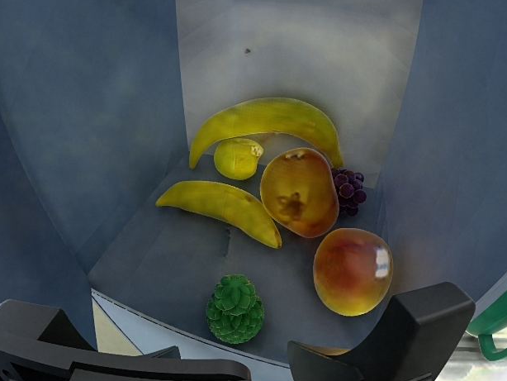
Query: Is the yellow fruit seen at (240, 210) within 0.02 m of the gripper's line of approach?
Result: no
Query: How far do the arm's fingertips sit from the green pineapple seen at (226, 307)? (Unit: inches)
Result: 1.1 in away.
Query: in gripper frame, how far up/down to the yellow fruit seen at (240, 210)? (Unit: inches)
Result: Go 1.4 in up.
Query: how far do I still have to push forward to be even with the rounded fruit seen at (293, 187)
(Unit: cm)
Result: Something like 10.8 cm.
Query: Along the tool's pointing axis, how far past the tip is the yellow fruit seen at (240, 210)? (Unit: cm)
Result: Close to 13.3 cm.
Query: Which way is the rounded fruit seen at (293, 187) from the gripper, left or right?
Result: right
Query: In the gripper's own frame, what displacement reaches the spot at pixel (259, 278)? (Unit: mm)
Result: Move 26 mm right, 14 mm down and 94 mm forward.
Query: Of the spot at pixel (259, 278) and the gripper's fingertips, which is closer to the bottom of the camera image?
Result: The gripper's fingertips are closer to the bottom edge than the spot at pixel (259, 278).
